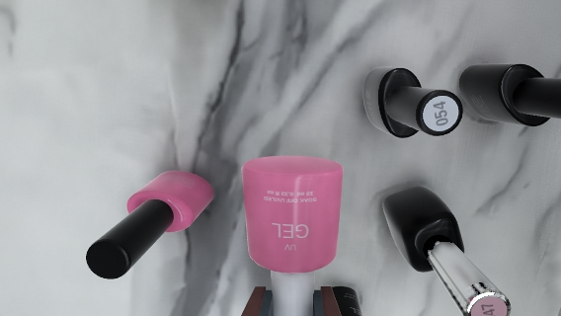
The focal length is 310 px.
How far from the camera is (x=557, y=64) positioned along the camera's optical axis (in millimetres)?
158

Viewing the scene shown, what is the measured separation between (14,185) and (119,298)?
94 mm

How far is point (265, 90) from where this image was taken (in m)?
0.174

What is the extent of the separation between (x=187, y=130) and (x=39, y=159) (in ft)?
0.294

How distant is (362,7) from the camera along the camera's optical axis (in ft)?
0.522

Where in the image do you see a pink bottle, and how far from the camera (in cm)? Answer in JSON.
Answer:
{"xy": [289, 244], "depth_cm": 10.4}

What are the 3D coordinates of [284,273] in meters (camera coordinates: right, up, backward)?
(0.002, -0.040, -0.109)

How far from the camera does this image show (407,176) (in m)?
0.180

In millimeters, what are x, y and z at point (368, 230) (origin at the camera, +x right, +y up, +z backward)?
(55, -45, -190)

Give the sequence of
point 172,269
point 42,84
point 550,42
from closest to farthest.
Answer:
point 550,42
point 42,84
point 172,269

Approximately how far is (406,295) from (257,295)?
12.9 centimetres

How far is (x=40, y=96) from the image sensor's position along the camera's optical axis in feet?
0.604

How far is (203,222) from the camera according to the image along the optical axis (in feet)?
0.644

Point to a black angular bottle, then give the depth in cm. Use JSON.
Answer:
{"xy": [408, 207], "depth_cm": 15.7}

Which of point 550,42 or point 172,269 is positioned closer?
point 550,42

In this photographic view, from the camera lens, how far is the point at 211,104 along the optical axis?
0.583 feet

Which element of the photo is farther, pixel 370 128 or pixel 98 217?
pixel 98 217

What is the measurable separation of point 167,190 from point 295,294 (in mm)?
83

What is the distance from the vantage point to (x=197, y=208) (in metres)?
0.162
